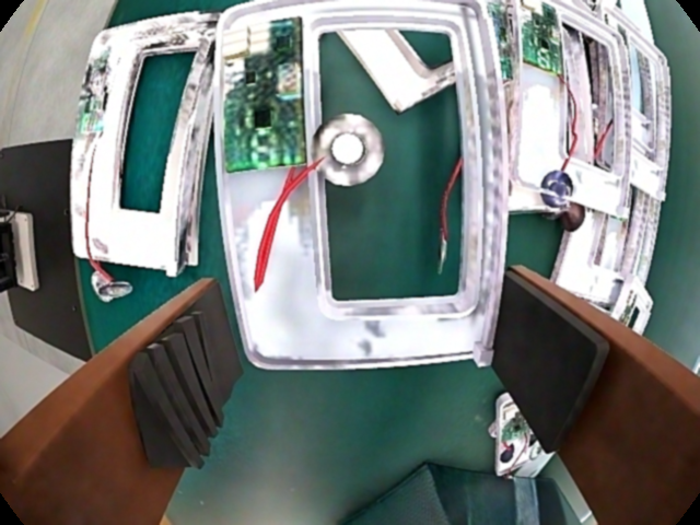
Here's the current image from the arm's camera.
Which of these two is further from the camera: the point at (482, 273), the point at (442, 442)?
The point at (442, 442).
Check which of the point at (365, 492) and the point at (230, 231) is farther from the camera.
The point at (365, 492).
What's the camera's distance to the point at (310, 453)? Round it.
0.13 metres.
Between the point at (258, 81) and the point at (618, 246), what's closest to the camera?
The point at (258, 81).
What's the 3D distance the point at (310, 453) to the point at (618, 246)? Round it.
0.21 metres.
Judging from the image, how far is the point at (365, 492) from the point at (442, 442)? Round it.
0.06 metres.
